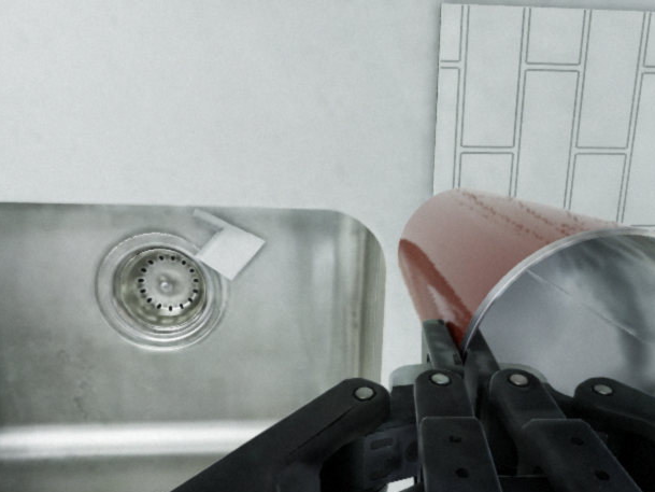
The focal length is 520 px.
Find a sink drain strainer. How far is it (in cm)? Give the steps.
Position in the image: (165, 293)
Edges: (132, 257), (193, 318)
Size in pixels = √((193 − 132)² + (318 − 257)²) = 86 px
True size ≈ 8.0 cm
Distance from the camera = focal length × true size ÷ size in pixels = 520 × 8.0 ÷ 86 = 48.4 cm
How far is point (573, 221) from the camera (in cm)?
15.8
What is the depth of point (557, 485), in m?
0.09
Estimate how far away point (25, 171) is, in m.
0.30
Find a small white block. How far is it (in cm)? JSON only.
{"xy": [236, 253], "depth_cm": 47.5}
